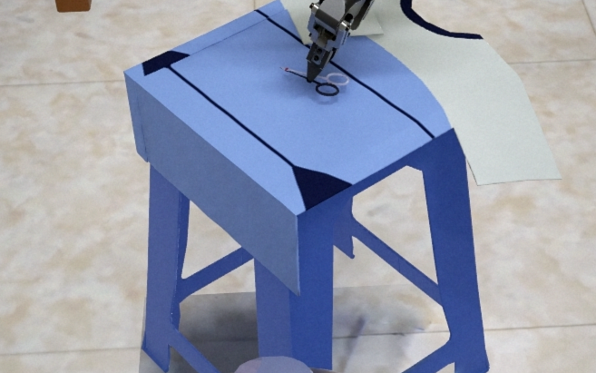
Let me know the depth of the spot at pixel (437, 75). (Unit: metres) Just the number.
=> 1.24
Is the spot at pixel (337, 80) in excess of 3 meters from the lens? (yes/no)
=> no
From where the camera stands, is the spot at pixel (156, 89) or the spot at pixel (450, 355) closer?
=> spot at pixel (156, 89)
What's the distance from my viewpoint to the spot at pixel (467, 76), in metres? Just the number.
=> 1.24
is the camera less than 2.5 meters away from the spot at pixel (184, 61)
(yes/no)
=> yes
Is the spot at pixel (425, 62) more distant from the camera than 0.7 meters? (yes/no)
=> yes
